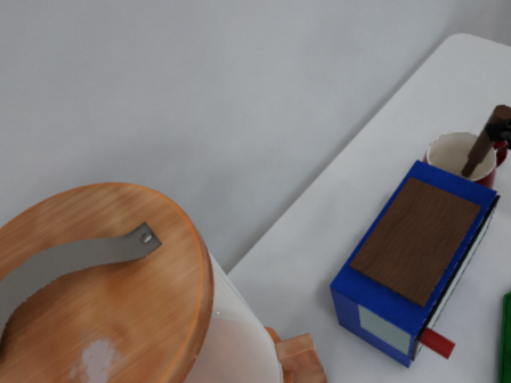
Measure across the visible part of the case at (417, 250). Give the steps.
Actual size ≈ 20.6 cm
Edges: (378, 349), (449, 172)
Size in the image = √((449 − 378)² + (349 − 172)²) = 191 px
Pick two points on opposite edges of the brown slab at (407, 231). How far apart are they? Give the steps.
Actual size ≈ 7.7 cm
Edges: (382, 217), (451, 257)
Size in the image = √((451 − 382)² + (257 − 217)²) = 80 px
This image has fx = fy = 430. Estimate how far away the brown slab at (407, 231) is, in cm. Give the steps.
Distance = focal length × actual size ÷ size in the image = 430 × 7.7 ÷ 80 = 41.4 cm
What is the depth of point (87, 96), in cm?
32.0
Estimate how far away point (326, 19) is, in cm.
49.0
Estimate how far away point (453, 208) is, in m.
0.438
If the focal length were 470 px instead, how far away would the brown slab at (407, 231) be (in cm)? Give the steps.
Distance = focal length × actual size ÷ size in the image = 470 × 7.7 ÷ 80 = 45.2 cm
